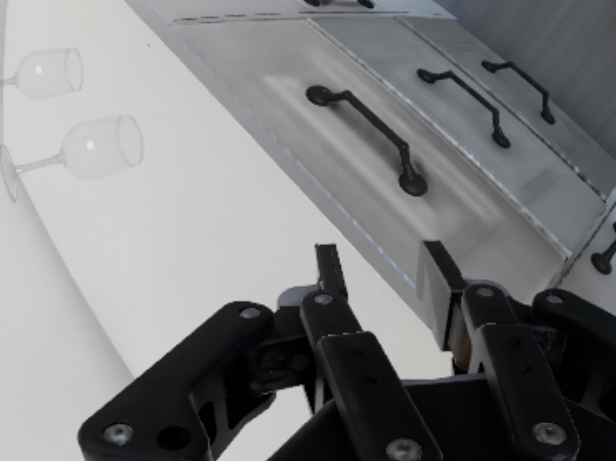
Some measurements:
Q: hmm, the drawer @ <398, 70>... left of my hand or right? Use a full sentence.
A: From the hand's current position, the drawer @ <398, 70> is to the right.
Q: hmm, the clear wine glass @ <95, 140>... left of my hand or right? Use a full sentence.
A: From the hand's current position, the clear wine glass @ <95, 140> is to the left.
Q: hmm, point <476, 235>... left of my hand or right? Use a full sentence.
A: From the hand's current position, point <476, 235> is to the right.
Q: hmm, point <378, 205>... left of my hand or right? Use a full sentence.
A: From the hand's current position, point <378, 205> is to the right.
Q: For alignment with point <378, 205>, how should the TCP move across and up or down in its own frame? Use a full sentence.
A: The sideways and vertical offset from the gripper's axis to point <378, 205> is 3.7 centimetres to the right and 4.5 centimetres down.
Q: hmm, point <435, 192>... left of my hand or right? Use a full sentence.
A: From the hand's current position, point <435, 192> is to the right.
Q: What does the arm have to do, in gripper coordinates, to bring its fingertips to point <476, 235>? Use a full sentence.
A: Using the gripper's own axes, the move from the fingertips to point <476, 235> is 12.4 centimetres to the right, 7.6 centimetres down and 21.4 centimetres forward.
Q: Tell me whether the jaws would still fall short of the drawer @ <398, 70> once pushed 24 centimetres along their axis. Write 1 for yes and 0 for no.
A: 1
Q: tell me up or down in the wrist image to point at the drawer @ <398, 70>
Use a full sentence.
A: To aim directly at the drawer @ <398, 70>, the end effector must shift, in its own camera frame, up.
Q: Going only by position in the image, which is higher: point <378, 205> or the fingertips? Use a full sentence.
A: Point <378, 205> is higher in the image.
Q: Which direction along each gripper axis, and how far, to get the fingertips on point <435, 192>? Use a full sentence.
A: Measured from the fingertips in gripper coordinates, point <435, 192> lies 9.2 centimetres to the right, 4.7 centimetres down and 24.0 centimetres forward.
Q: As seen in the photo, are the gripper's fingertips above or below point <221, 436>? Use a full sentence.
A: In the photo, the gripper's fingertips are above point <221, 436>.
